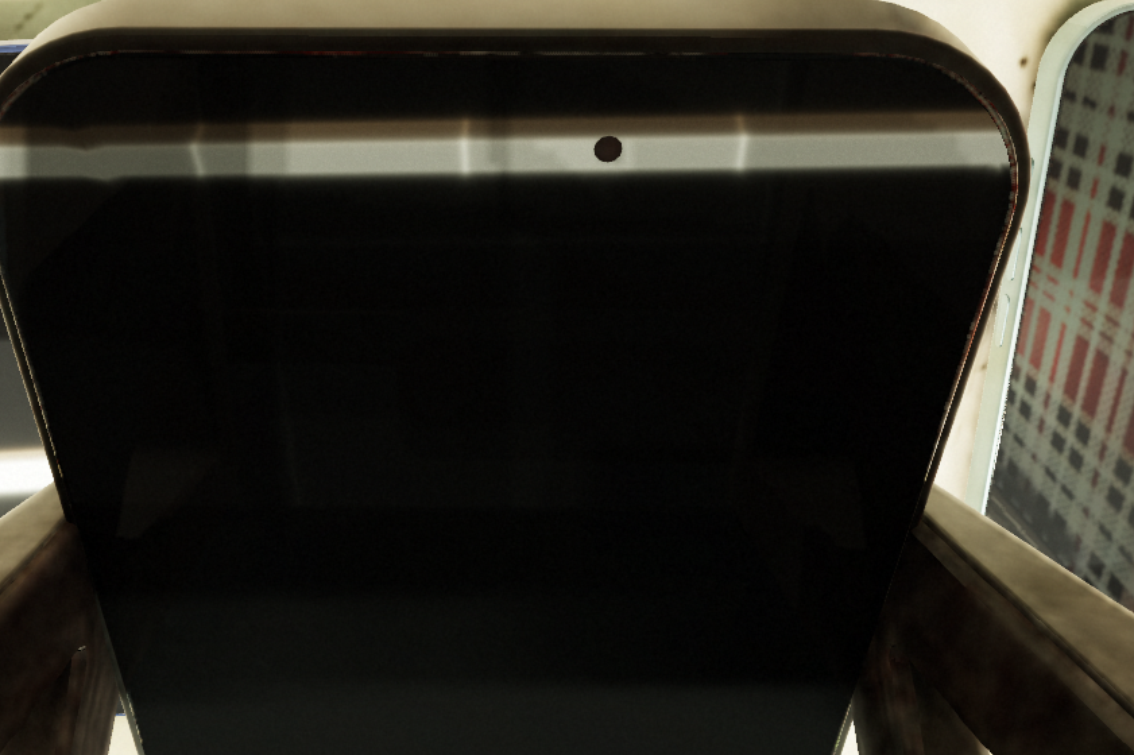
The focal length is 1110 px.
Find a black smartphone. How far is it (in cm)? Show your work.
Location: (449, 538)
Edges: (47, 457), (942, 457)
Apparent span = 942 - 47 = 895 px
Actual span ~ 7.0 cm
Distance = focal length * actual span / apparent span = 1110 * 7.0 / 895 = 8.7 cm
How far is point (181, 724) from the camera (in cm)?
10.8
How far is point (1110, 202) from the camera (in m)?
0.205
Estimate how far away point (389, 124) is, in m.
0.070
